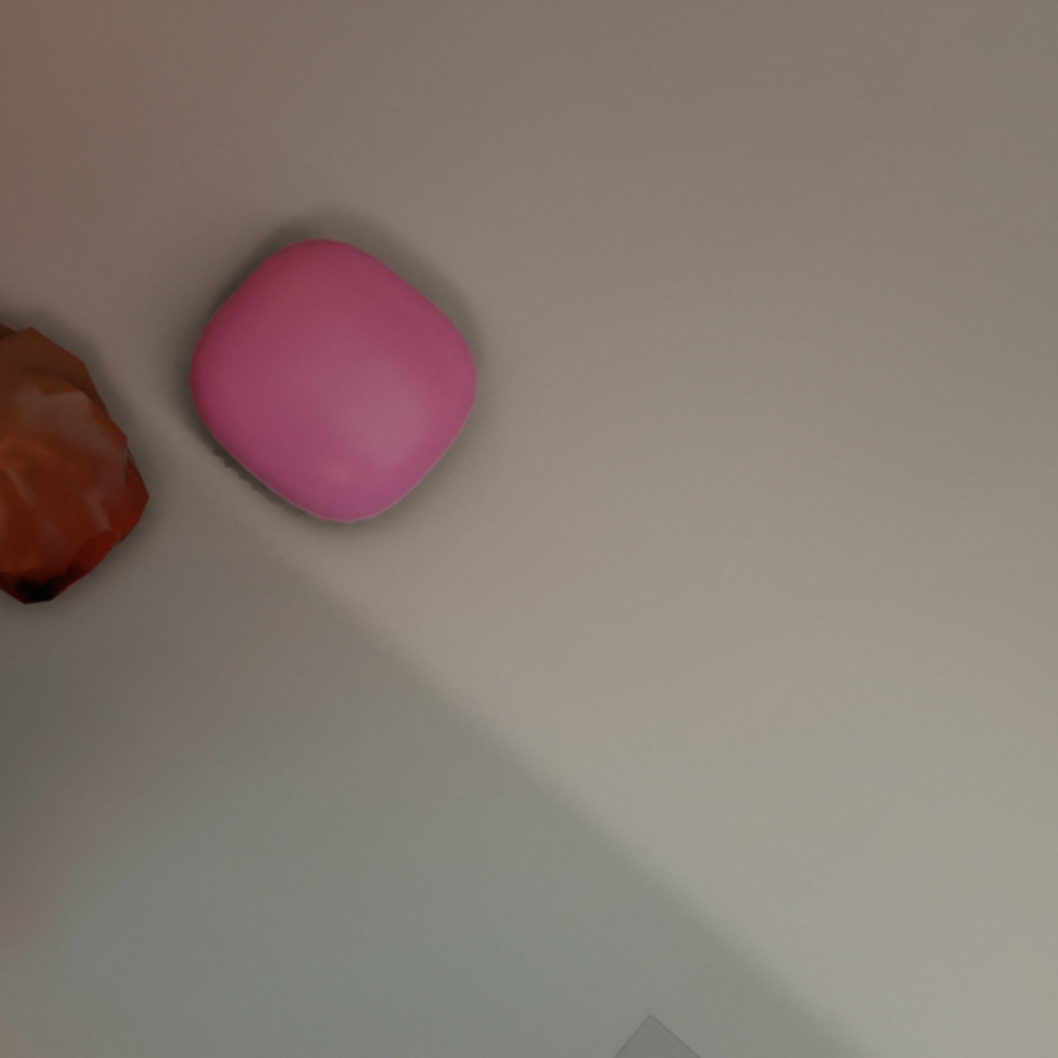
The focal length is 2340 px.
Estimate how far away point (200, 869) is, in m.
0.70
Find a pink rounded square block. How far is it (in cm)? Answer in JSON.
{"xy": [319, 413], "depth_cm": 68.7}
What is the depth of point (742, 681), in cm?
72.2
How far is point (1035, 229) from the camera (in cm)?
74.5
